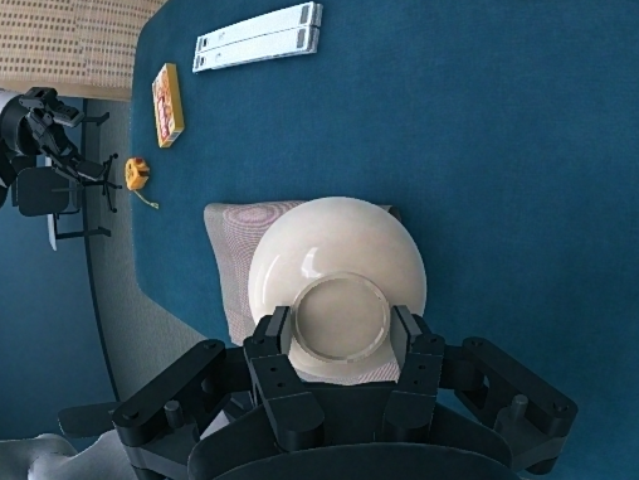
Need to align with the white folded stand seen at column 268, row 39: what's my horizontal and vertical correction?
Left 8.0cm, up 24.3cm
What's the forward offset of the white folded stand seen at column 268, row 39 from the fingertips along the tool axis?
24.8cm
